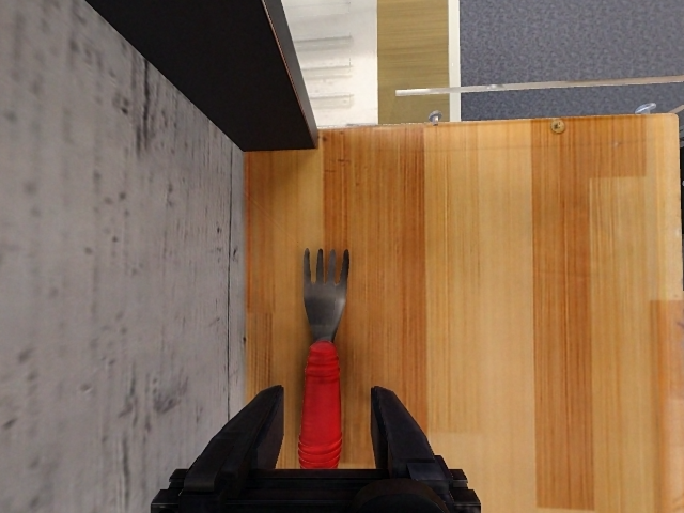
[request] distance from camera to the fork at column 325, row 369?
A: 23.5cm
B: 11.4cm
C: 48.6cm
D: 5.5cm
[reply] B
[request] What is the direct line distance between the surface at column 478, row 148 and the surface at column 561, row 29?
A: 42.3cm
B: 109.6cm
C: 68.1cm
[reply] B
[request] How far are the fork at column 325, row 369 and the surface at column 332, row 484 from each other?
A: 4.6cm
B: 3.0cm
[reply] A
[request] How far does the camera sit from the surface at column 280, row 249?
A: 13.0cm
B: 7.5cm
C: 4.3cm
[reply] A
